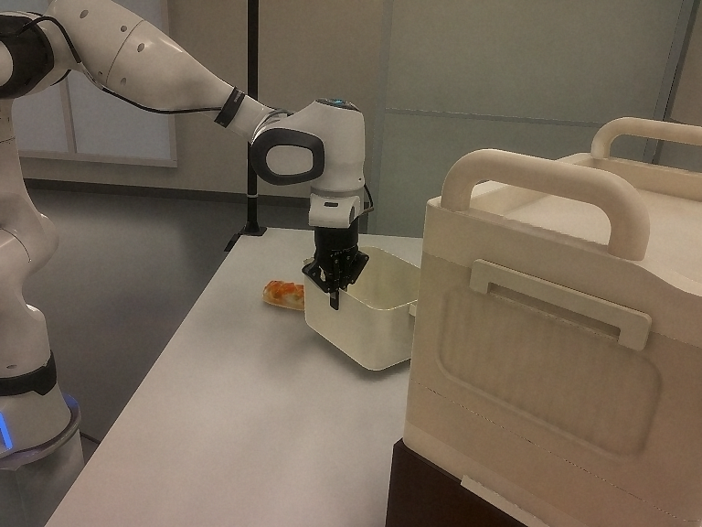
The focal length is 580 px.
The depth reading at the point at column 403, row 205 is two hundred twenty-one centimetres.
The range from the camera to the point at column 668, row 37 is one hundred ninety-one centimetres.
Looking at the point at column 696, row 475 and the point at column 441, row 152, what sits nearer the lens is the point at column 696, row 475.
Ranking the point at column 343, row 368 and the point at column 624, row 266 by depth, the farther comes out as the point at column 343, row 368.
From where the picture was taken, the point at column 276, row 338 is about one hundred fifteen centimetres away.
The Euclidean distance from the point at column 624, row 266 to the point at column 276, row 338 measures eighty-five centimetres.
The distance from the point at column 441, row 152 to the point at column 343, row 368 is one hundred twenty-six centimetres.
